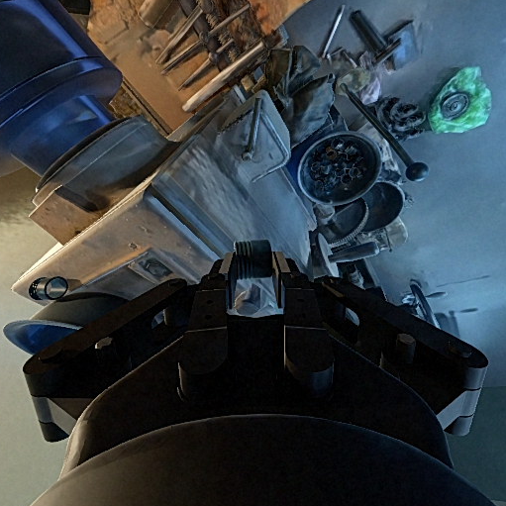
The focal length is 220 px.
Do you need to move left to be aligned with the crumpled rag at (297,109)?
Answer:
No.
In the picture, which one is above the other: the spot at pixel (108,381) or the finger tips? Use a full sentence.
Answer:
The finger tips appear above the spot at pixel (108,381) in the picture.
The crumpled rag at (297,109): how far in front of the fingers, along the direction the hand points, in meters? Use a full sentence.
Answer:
The approach-axis offset between the TCP and the crumpled rag at (297,109) is 0.361 m.
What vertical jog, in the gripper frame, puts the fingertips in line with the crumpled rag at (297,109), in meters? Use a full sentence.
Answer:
In the gripper's frame, the crumpled rag at (297,109) sits relative to its pointing line, up or down, at 0.193 m up.
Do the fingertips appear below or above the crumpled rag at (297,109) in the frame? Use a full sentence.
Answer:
The fingertips appear below the crumpled rag at (297,109) in the frame.
